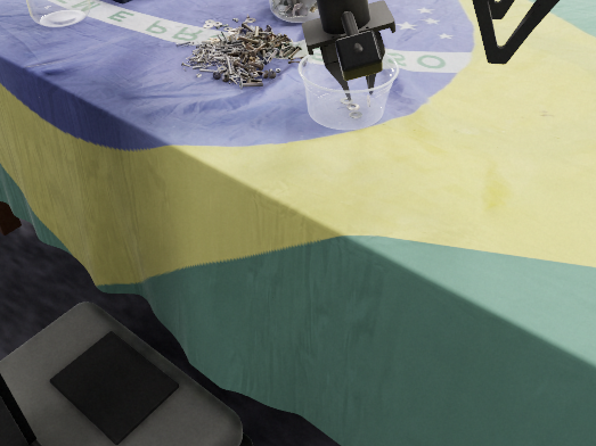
(1) Which is the more distant of pixel (x=456, y=292) and pixel (x=43, y=381)? Answer in JSON.
Solution: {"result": "pixel (x=43, y=381)"}
(2) Distance from pixel (x=43, y=381) to pixel (x=409, y=99)? [millimetres] Answer in JSON.
Solution: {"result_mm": 827}
(3) Say the depth of pixel (x=475, y=216). [millimetres] Answer in JSON.
Solution: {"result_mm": 624}
(4) I want to know how far pixel (x=589, y=402) is from the camera. [millimetres] Answer in JSON.
Solution: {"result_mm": 513}
(5) Pixel (x=448, y=404) vs pixel (x=409, y=99): is the first one farther from the camera? Answer in JSON.
Solution: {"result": false}
(6) camera to pixel (x=535, y=442) distance pls
[millimetres] Answer in JSON.
Solution: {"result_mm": 575}
